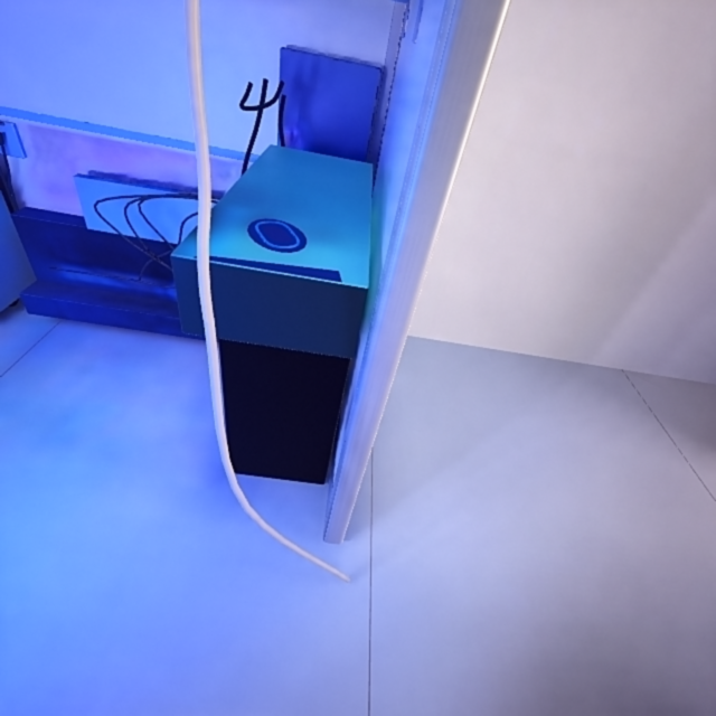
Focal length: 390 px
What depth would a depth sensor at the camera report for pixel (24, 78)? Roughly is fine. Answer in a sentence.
It's roughly 0.77 m from the lens.
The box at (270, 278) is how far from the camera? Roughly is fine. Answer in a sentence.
The depth is 0.38 m.
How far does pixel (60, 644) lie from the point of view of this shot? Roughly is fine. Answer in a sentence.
It's 0.52 m away.
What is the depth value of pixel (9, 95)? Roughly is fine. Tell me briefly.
Roughly 0.79 m.
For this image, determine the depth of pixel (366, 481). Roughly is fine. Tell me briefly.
0.79 m.
